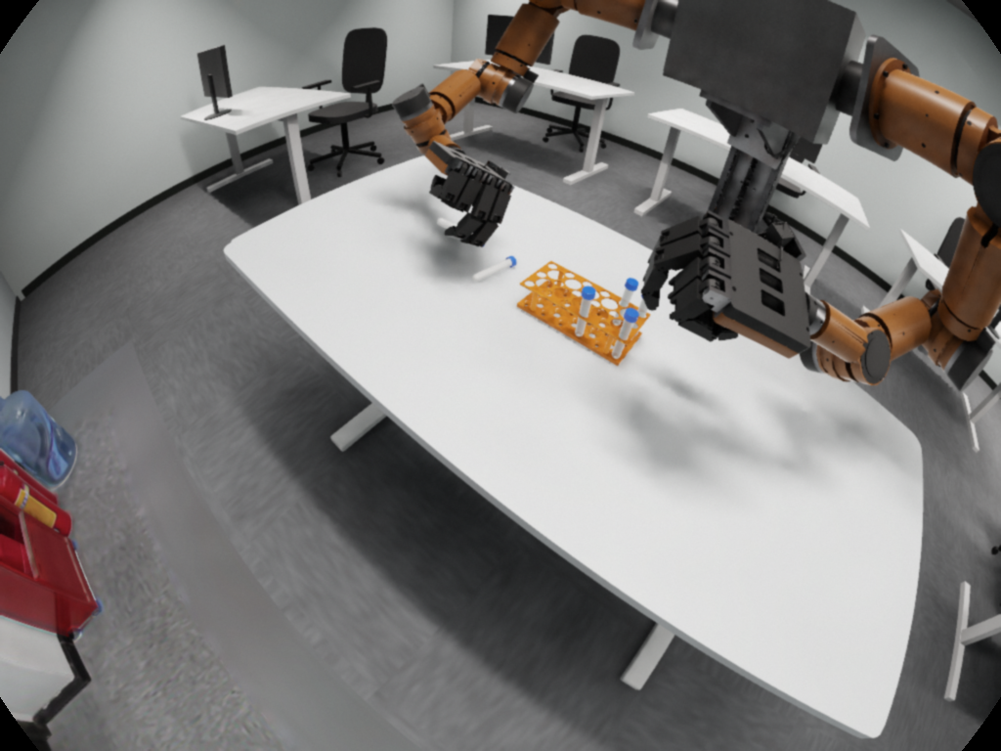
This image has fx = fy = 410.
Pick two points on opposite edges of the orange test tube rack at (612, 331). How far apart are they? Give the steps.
Physical size ≈ 21.8 cm
Opposite edges: (527, 277), (636, 341)
Size in pixels = √((636 − 527)² + (341 − 277)²) = 126 px
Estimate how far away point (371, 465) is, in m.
1.294
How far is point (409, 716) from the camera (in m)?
0.810
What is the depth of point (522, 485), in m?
0.506
